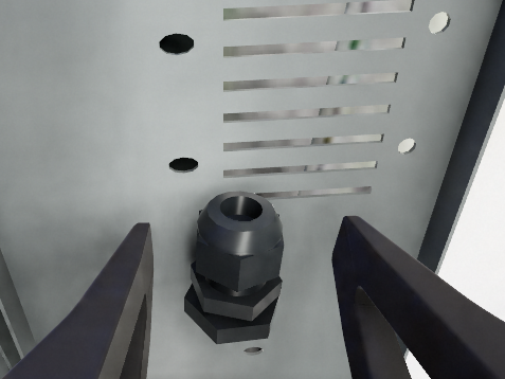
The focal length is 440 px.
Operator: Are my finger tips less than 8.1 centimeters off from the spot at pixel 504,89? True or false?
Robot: True.
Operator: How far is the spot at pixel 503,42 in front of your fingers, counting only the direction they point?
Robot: Approximately 15 millimeters.
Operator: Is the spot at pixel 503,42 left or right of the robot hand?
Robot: Right.
